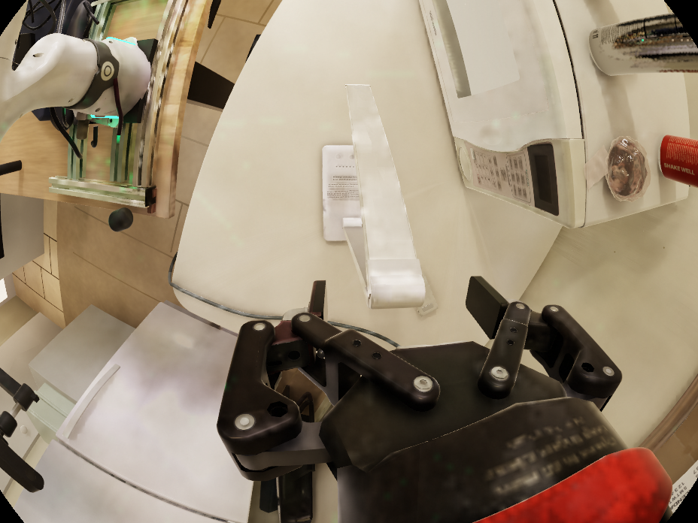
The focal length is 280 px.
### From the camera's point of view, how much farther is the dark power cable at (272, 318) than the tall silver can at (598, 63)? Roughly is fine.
44 centimetres

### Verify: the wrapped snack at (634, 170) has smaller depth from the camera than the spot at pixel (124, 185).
yes

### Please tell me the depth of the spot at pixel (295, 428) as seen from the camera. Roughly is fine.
7 centimetres

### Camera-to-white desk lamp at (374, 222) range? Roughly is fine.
20 centimetres

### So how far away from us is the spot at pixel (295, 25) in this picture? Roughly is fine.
39 centimetres

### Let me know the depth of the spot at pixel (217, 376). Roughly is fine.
112 centimetres

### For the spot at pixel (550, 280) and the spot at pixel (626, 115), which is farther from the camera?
the spot at pixel (550, 280)

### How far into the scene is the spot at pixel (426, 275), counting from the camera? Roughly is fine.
60 centimetres

